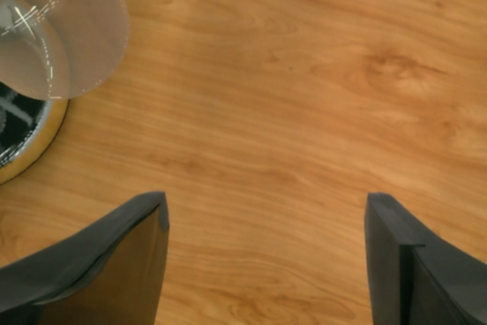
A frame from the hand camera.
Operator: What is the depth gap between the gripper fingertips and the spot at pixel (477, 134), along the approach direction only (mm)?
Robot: about 212 mm
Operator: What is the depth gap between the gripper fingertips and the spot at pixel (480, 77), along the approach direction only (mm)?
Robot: about 248 mm
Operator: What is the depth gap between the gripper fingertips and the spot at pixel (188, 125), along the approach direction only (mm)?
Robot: about 216 mm
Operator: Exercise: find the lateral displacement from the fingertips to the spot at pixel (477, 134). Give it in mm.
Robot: right 135 mm
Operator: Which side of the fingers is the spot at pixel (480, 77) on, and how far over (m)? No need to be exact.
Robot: right 0.14 m
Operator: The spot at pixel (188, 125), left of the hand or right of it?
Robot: left
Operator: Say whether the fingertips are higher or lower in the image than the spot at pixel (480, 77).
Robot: lower
